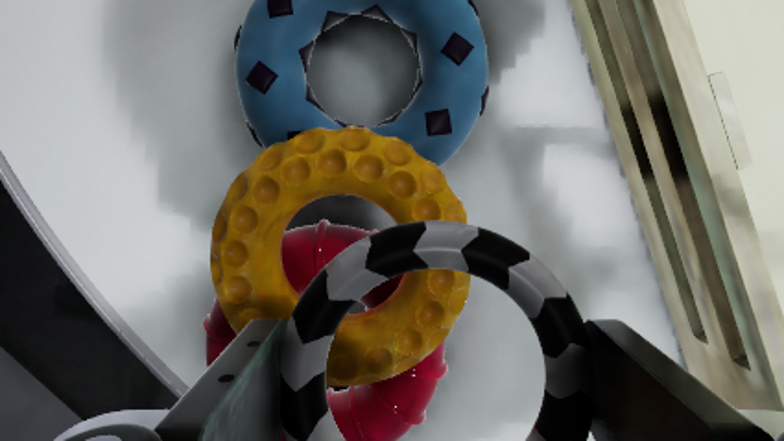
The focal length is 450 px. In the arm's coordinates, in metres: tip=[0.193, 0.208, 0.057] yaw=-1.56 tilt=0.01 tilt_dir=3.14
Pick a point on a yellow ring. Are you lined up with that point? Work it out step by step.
Yellow ring: pixel (366, 166)
Spot straight below the gripper: (421, 283)
Gap right in the image ≈ -0.018 m
Gap up in the image ≈ 0.037 m
Image right, in the arm's axes = (cos(yaw), sin(yaw)) = (cos(-1.56), sin(-1.56)) = (0.011, -1.000)
Image up, in the arm's axes = (-sin(yaw), cos(yaw)) = (1.000, 0.011)
Move = gap right × image right + gap up × image up = -0.018 × (0.011, -1.000) + 0.037 × (1.000, 0.011) = (0.037, 0.018) m
New position = tip + move = (0.193, 0.208) + (0.037, 0.018) = (0.230, 0.226) m
Distance to move = √(0.037² + 0.018²) = 0.041 m
Lined up (within 0.02 m)? 0.041 ≥ 0.02, so no
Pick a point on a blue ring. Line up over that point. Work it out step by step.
Blue ring: pixel (456, 28)
Spot straight below the gripper: (421, 283)
Gap right in the image ≈ 0.013 m
Gap up in the image ≈ 0.086 m
Image right, in the arm's axes = (cos(yaw), sin(yaw)) = (cos(-1.56), sin(-1.56)) = (0.011, -1.000)
Image up, in the arm's axes = (-sin(yaw), cos(yaw)) = (1.000, 0.011)
Move = gap right × image right + gap up × image up = 0.013 × (0.011, -1.000) + 0.086 × (1.000, 0.011) = (0.086, -0.012) m
New position = tip + move = (0.193, 0.208) + (0.086, -0.012) = (0.279, 0.196) m
Distance to move = √(0.086² + (-0.012)²) = 0.087 m
Lined up before moving (within 0.02 m)? 0.087 ≥ 0.02, so no
